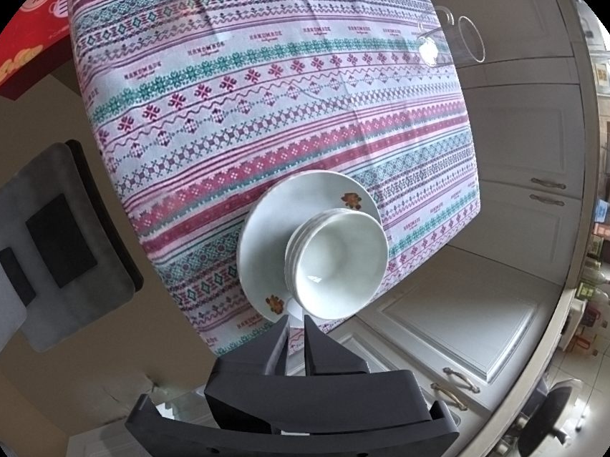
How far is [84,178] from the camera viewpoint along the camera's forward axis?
0.485 m

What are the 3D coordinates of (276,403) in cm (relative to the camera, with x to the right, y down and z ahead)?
(-0.9, 5.3, 6.3)

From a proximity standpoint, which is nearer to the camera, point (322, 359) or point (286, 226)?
point (322, 359)

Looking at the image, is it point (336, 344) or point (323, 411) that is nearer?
point (323, 411)

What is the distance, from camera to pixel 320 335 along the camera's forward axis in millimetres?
108

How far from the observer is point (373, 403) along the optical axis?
2.38 inches

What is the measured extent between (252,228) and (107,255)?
0.513 meters

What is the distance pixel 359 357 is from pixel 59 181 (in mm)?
695

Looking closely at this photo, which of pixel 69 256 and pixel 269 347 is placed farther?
pixel 69 256

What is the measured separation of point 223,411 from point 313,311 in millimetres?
164

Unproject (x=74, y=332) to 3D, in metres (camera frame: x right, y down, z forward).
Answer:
(-0.653, 0.282, 0.460)

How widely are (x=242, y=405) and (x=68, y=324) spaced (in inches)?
30.00

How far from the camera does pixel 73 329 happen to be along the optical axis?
0.453 metres

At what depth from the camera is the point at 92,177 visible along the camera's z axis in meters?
0.521

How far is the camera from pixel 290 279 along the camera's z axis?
215 millimetres

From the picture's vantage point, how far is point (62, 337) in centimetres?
43.9

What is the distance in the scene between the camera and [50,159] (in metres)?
0.368
